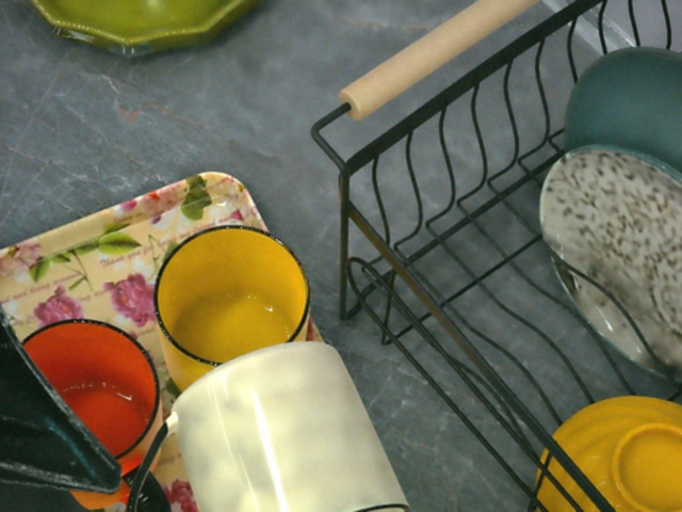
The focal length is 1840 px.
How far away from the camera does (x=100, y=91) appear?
47.17 inches

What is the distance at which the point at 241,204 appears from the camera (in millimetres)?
1154

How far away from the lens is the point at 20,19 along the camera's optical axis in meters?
1.219

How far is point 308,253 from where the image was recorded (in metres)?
1.154

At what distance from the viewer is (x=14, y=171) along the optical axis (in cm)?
117.0

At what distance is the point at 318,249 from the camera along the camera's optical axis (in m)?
1.156

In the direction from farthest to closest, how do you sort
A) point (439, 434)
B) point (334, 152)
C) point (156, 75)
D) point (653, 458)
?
point (156, 75) > point (439, 434) > point (653, 458) > point (334, 152)

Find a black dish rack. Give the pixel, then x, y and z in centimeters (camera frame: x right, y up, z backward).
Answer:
(393,77), at (2.8, 9.5, -98.1)

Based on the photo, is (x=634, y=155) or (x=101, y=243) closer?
(x=634, y=155)

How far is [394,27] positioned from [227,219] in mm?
183

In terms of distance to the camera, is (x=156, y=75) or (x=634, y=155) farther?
(x=156, y=75)

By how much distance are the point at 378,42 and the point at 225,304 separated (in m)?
0.220

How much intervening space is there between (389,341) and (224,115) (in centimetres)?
20.0

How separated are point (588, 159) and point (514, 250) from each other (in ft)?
0.292

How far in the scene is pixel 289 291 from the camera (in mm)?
1093

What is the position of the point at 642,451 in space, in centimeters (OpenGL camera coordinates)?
(16.9, -11.0, -103.0)

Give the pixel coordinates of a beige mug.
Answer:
[317, 441]

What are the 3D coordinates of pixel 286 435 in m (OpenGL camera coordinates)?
(-0.024, -0.078, -0.799)

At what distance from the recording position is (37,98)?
1.194 meters
